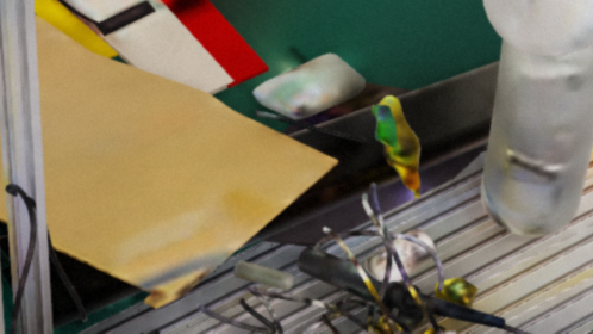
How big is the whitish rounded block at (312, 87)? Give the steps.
True size ≈ 11.5 cm
Edge pixels: (268, 108), (353, 69)
Size in pixels = √((353 - 268)² + (108 - 69)²) = 94 px
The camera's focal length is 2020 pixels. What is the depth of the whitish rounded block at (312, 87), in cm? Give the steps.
Distance = focal length × true size / size in pixels = 2020 × 11.5 / 94 = 247.1 cm
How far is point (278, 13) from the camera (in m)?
2.589
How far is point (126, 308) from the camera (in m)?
2.240
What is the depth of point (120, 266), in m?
2.191
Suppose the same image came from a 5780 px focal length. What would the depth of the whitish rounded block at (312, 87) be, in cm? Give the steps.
Distance = focal length × true size / size in pixels = 5780 × 11.5 / 94 = 707.1 cm
